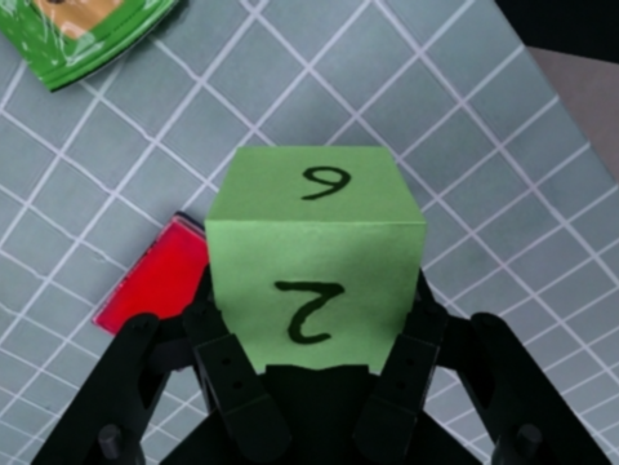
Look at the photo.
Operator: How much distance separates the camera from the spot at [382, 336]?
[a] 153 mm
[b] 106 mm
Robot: a
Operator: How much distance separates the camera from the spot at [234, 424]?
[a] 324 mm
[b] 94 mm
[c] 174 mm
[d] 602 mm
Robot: b
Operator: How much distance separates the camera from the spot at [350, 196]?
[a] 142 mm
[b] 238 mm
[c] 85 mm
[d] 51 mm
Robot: a
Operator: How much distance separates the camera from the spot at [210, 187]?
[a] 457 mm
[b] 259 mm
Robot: b
